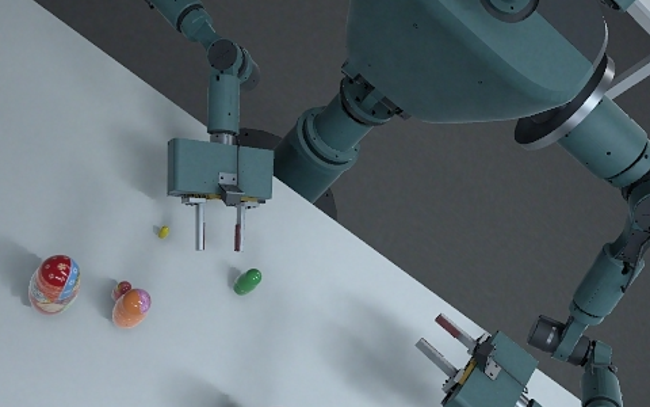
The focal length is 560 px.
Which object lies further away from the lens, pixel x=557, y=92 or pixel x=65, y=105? Pixel x=65, y=105.
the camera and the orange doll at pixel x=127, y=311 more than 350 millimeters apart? Yes.
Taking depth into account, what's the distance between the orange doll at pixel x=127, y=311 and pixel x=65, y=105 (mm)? Approx. 367 millimeters.
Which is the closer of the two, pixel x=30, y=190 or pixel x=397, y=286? Pixel x=30, y=190.
